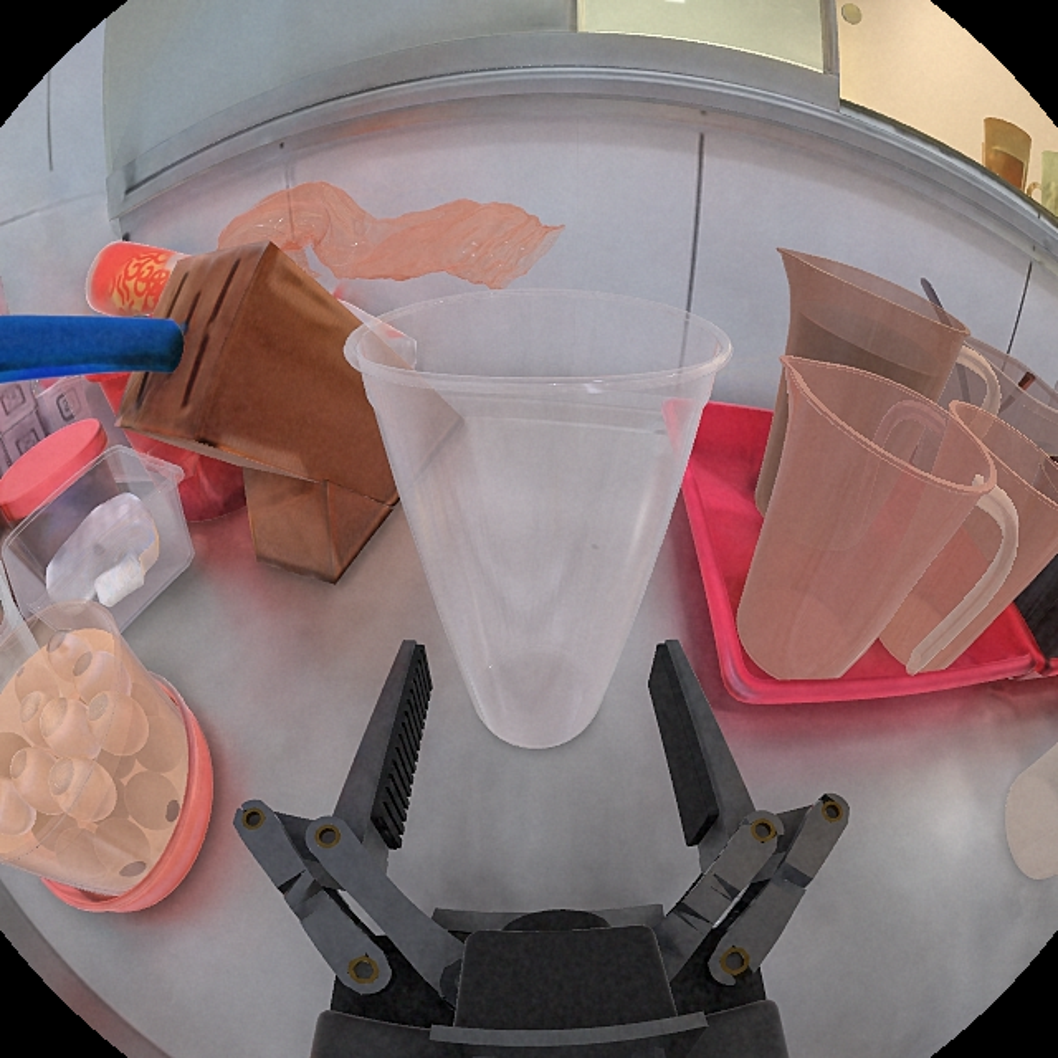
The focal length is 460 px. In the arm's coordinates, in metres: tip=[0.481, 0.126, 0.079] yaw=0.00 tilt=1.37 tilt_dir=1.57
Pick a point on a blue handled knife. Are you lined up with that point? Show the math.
Blue handled knife: at (146, 338)
Spot straight below the gripper: (538, 710)
Error right in the picture ≈ -0.154 m
Error up in the picture ≈ 0.049 m
Picture right, in the arm's axes = (cos(yaw), sin(yaw)) = (cos(0.00), sin(0.00)) = (1.000, 0.000)
Picture up, in the arm's axes = (-sin(yaw), cos(yaw)) = (0.000, 1.000)
Move = error right * picture right + error up * picture up = -0.154 * (1.000, 0.000) + 0.049 * (0.000, 1.000) = (-0.154, 0.049) m
New position = tip + move = (0.481, 0.126) + (-0.154, 0.049) = (0.327, 0.175) m
Distance to move = sqrt((-0.154)^2 + 0.049^2) = 0.162 m
Lined up (within 0.02 m)? 0.162 >= 0.02, so no
